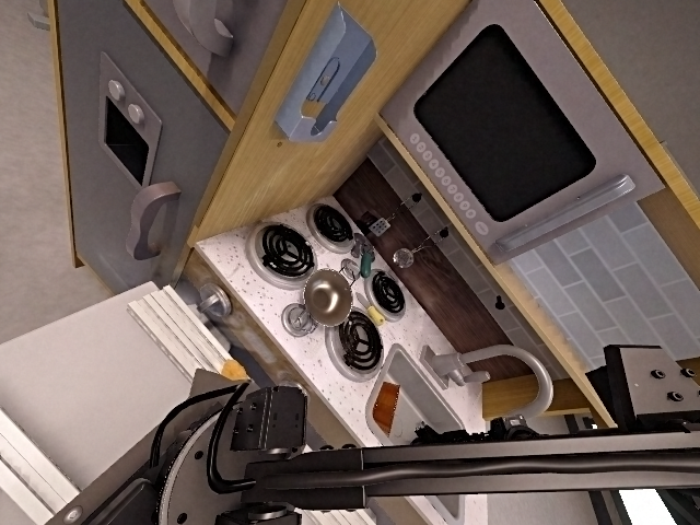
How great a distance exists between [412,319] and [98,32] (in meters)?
0.686

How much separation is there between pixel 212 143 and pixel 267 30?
12.5cm

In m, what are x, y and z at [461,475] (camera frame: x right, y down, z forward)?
(0.057, 0.110, 0.122)

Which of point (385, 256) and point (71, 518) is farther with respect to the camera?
point (385, 256)

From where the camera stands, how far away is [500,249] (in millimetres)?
362

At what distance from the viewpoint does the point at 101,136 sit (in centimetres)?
34.6

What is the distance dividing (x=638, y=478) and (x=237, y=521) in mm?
201

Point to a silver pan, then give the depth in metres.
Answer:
(326,298), 0.427 metres

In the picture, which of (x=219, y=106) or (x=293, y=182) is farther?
(x=293, y=182)

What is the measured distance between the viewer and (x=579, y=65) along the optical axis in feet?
0.866

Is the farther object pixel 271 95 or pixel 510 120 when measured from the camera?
pixel 510 120

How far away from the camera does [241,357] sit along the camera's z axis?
0.418 m

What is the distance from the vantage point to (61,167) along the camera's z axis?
2.558ft

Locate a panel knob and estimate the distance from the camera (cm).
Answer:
[213, 302], 34.2 cm

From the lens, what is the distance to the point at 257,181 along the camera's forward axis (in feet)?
0.988

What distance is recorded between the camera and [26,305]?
59.2 centimetres

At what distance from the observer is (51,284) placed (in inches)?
25.10

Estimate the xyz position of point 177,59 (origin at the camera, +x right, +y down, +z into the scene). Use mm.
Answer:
(-172, -203, 237)

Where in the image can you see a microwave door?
(466, 129)

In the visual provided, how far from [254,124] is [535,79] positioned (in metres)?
0.335

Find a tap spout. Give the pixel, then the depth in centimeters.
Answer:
(548, 394), 39.5 centimeters
